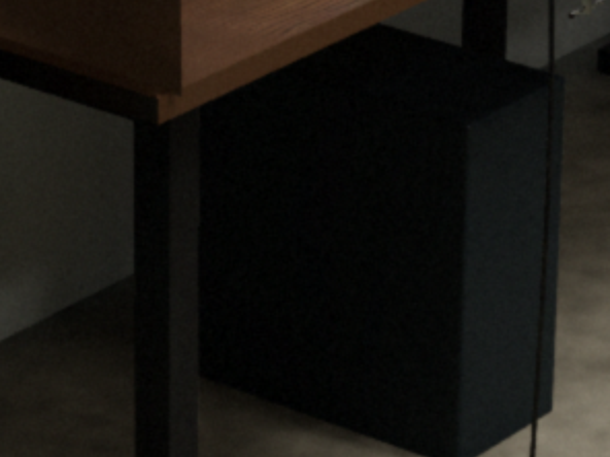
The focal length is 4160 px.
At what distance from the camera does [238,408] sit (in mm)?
4806

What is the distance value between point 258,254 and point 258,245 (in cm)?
1.0

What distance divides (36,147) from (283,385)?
1.386ft

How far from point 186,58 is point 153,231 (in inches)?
6.77

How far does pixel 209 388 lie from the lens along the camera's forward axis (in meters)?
4.85

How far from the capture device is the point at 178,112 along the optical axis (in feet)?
12.30

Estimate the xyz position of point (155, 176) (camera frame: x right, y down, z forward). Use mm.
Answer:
(-138, -48, 3841)

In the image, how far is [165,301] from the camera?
12.745 ft

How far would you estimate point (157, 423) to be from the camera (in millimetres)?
3944

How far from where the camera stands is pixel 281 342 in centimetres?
477.5

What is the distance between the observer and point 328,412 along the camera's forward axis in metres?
4.76

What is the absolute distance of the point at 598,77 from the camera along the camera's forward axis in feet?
18.88

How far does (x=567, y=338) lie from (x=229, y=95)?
0.57m

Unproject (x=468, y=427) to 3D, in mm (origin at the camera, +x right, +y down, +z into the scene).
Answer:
(184, 223, 4662)

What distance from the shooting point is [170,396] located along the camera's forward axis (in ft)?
12.87

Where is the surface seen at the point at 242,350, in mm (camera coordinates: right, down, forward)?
(-73, 142, 4819)
